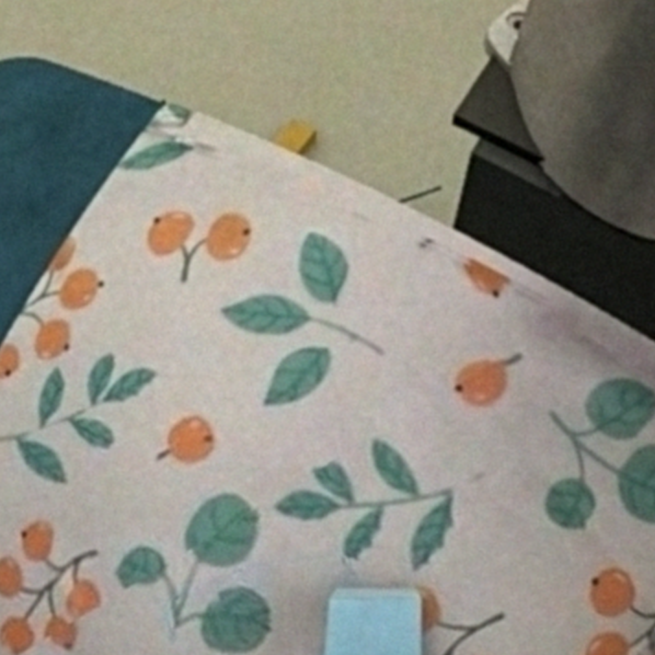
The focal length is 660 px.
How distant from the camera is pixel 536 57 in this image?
0.274 m

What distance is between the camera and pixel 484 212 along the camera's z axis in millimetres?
349

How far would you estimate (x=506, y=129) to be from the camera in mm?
297

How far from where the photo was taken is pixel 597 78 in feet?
0.780

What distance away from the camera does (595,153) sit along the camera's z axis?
0.865 ft

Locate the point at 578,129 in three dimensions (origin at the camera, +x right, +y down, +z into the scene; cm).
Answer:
(10.6, -8.8, 26.4)

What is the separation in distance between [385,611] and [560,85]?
0.226m

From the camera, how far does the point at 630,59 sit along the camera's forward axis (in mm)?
216

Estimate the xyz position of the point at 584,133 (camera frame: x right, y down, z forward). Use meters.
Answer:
(0.108, -0.086, 0.262)

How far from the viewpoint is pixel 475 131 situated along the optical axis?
30.4 cm

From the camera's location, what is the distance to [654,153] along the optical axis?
9.49 inches
